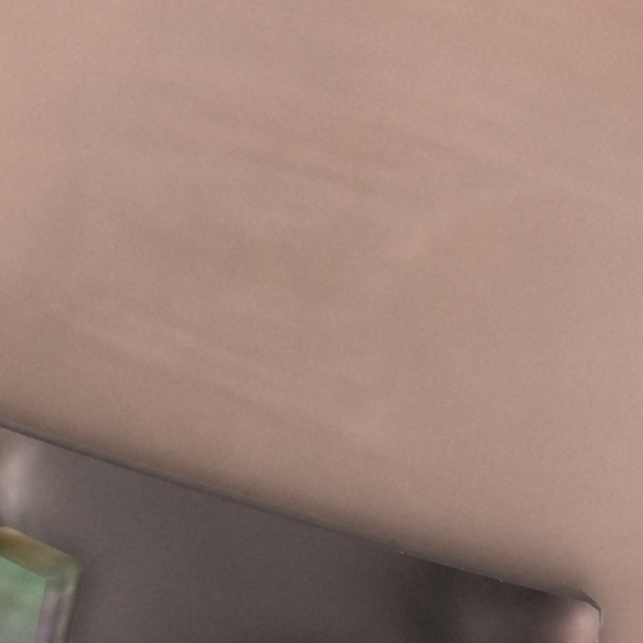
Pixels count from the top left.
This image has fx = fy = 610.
How far away does the surface at 44,519 sit from the point where this was shot? around 14.5 centimeters
How far away does the surface at 117,579 sit from the point where this was shot? around 14.0 centimeters
How far away does the surface at 306,588 sit from the point where this was shot? around 13.4 centimeters
How far away does the surface at 164,534 sit from the point where this was shot? around 14.1 centimeters
How far away does the surface at 27,500 sit from the point where this was shot? around 14.7 centimeters
How far away does the surface at 430,612 sit from the point where this was shot? around 13.0 centimeters
